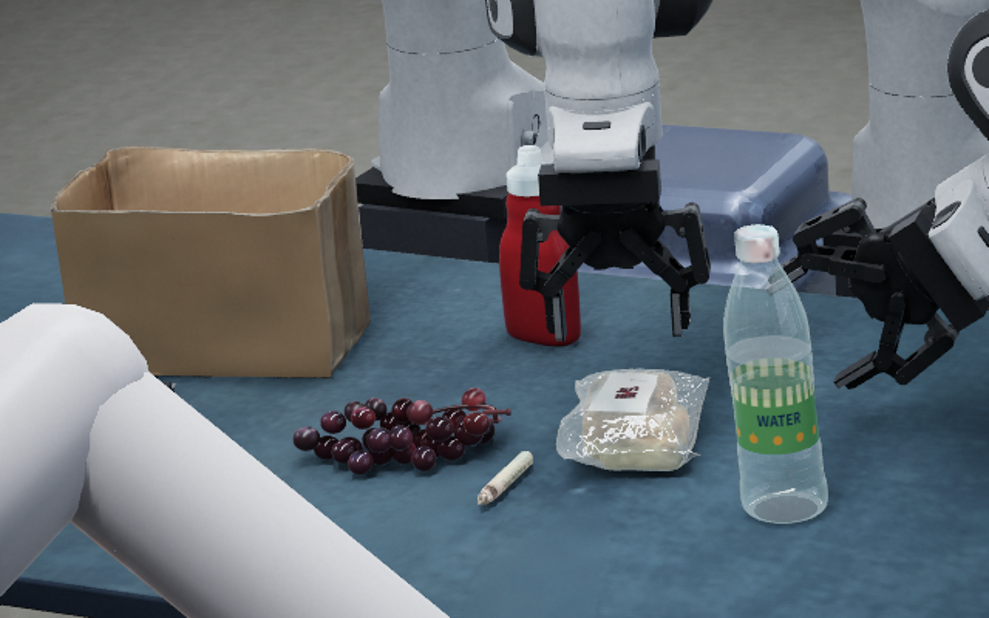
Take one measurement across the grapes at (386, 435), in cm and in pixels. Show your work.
Real size ≈ 16.3 cm
Opposite edges: (293, 444), (494, 425)
Size in pixels = √((494 − 293)² + (444 − 425)²) = 202 px
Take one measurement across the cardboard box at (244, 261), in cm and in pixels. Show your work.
Real size ≈ 26.3 cm
Opposite edges: (58, 261), (364, 261)
Size in pixels = 364 − 58 = 306 px
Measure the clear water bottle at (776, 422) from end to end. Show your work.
Real size ≈ 20.1 cm
Opposite edges: (760, 262), (787, 523)
Size in pixels = √((787 − 760)² + (523 − 262)²) = 262 px
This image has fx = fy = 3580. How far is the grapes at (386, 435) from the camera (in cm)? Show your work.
Distance from the camera = focal length × real size ÷ size in pixels = 3580 × 16.3 ÷ 202 = 288.9 cm
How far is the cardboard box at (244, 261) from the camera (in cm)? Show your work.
Distance from the camera = focal length × real size ÷ size in pixels = 3580 × 26.3 ÷ 306 = 307.7 cm
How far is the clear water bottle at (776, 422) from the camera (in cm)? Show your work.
Distance from the camera = focal length × real size ÷ size in pixels = 3580 × 20.1 ÷ 262 = 274.6 cm
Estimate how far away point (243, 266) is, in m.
3.005
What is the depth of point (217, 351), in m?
3.047
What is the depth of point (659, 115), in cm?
273.5
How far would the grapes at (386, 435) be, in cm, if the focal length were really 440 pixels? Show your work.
Distance from the camera = focal length × real size ÷ size in pixels = 440 × 16.3 ÷ 202 = 35.5 cm
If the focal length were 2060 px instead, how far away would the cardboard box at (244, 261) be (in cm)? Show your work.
Distance from the camera = focal length × real size ÷ size in pixels = 2060 × 26.3 ÷ 306 = 177.1 cm
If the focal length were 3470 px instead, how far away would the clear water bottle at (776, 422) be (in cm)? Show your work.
Distance from the camera = focal length × real size ÷ size in pixels = 3470 × 20.1 ÷ 262 = 266.2 cm
